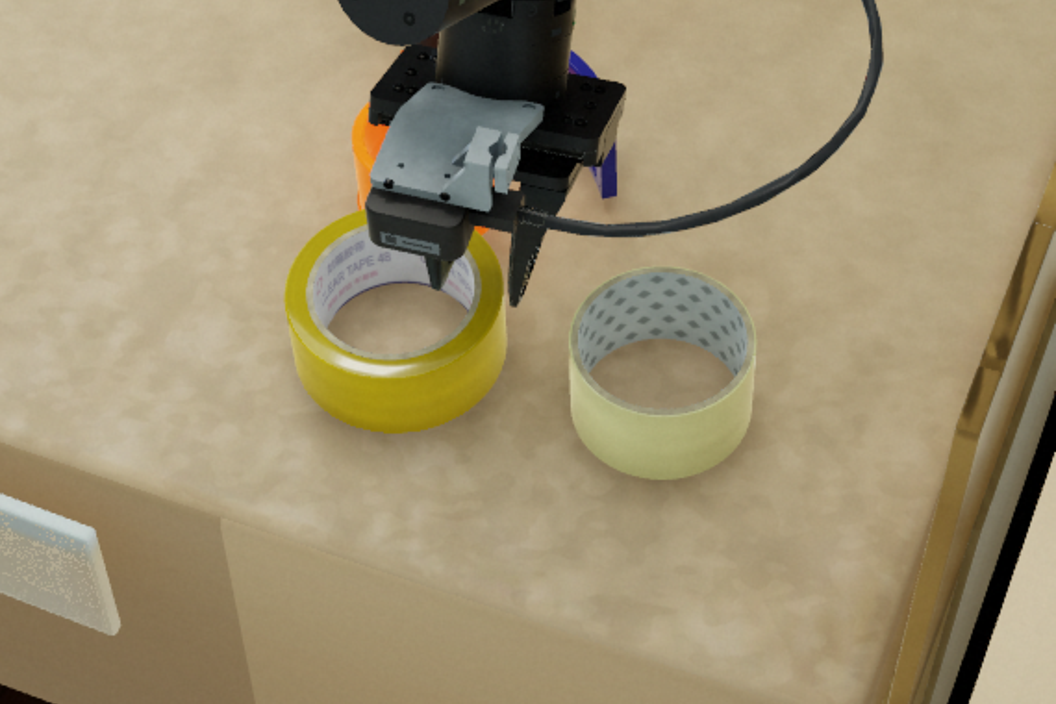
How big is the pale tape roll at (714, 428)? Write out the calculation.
Physical size ~ 9.8 cm
Edge pixels: (662, 267), (662, 479)
Size in the image = 479 - 267 = 212 px
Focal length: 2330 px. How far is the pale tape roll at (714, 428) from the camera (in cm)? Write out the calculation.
Distance = focal length * physical size / size in the image = 2330 * 9.8 / 212 = 107.7 cm
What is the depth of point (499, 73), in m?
0.982
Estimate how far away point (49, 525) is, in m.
1.078
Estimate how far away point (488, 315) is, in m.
1.080
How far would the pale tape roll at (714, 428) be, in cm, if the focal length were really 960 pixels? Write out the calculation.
Distance = focal length * physical size / size in the image = 960 * 9.8 / 212 = 44.4 cm
